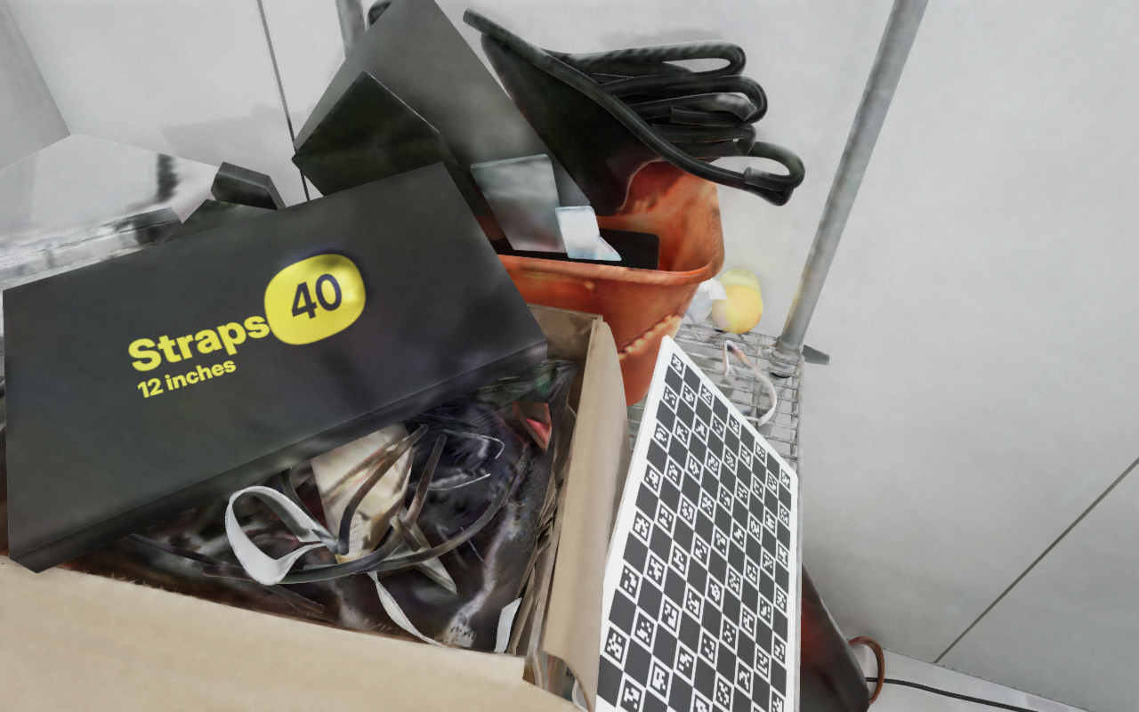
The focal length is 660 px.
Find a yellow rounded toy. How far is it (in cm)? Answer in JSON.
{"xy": [737, 289], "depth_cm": 75.8}
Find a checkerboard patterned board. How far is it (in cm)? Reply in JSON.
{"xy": [711, 523], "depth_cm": 48.7}
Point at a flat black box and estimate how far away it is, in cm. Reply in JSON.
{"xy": [224, 402], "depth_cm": 33.3}
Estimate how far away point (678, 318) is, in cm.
58.3
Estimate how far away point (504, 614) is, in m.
0.333
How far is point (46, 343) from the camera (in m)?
0.348
